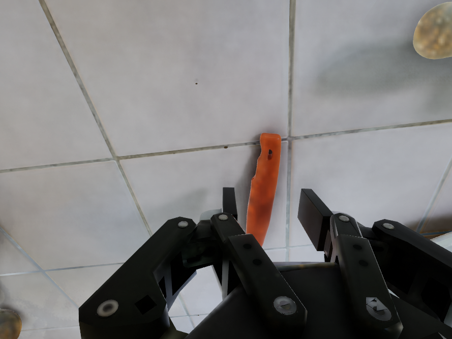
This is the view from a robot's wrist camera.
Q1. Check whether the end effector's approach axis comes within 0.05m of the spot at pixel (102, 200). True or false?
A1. False

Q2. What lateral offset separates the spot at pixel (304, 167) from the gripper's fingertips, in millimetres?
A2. Right: 27mm

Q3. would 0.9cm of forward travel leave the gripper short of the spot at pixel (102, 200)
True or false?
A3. True

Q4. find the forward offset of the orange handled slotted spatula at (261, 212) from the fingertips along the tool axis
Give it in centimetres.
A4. Approx. 0.5cm

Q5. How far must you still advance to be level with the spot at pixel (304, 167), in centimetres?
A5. Approx. 1.0cm

